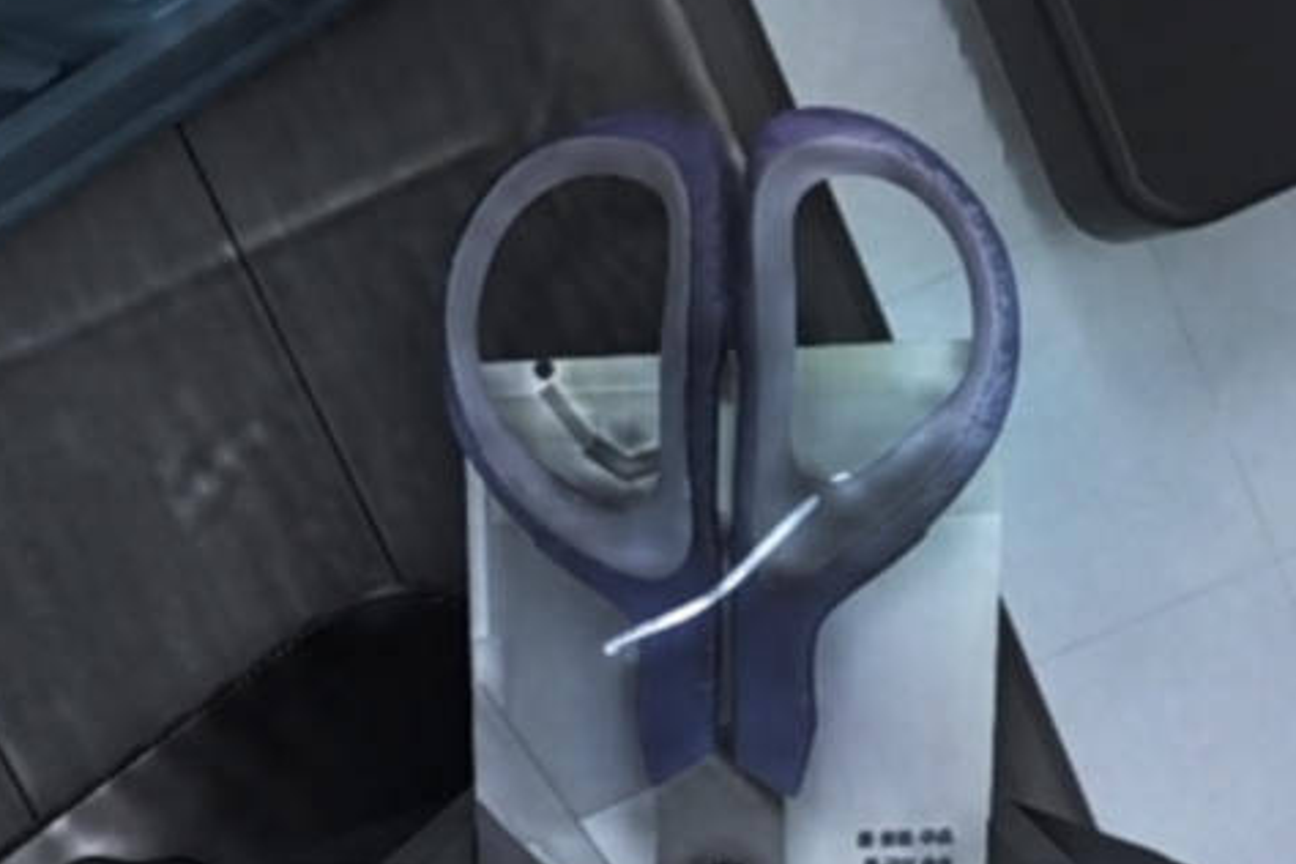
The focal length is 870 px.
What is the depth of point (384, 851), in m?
0.114
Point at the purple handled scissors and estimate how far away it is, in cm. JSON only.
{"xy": [679, 605], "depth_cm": 11.2}
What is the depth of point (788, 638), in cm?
11.2
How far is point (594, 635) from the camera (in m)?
0.122
